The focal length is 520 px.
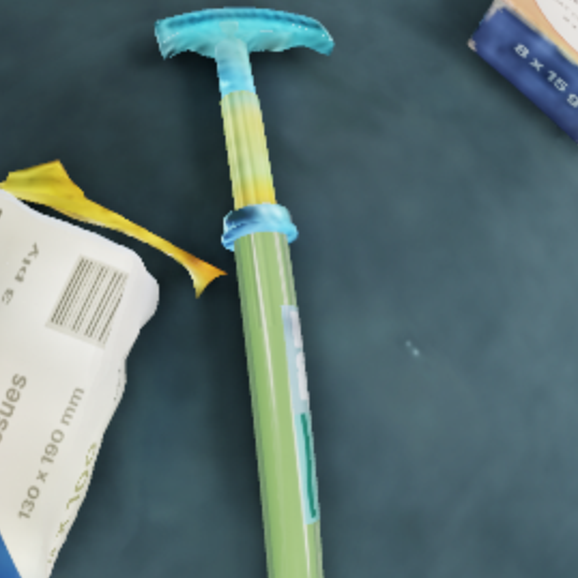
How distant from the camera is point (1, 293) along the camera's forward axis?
15.2 centimetres

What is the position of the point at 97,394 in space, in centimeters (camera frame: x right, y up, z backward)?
(-6.3, -3.4, -15.9)

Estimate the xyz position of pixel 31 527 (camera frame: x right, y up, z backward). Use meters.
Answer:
(-0.082, -0.076, -0.138)

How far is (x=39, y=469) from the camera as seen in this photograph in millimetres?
143

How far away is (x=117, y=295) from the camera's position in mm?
163

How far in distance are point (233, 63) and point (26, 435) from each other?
18.0 centimetres

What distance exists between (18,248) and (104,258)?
0.101 feet

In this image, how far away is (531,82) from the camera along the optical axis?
0.891 ft

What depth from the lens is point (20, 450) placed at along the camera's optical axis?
5.63 inches

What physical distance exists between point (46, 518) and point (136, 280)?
86mm

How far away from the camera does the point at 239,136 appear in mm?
213

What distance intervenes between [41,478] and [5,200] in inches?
3.85

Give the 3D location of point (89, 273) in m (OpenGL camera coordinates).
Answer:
(-0.065, 0.006, -0.161)

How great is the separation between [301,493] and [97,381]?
0.085 meters

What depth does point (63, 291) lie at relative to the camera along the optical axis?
158 millimetres

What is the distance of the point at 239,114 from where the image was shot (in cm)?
21.5

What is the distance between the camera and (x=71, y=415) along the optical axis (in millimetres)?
151
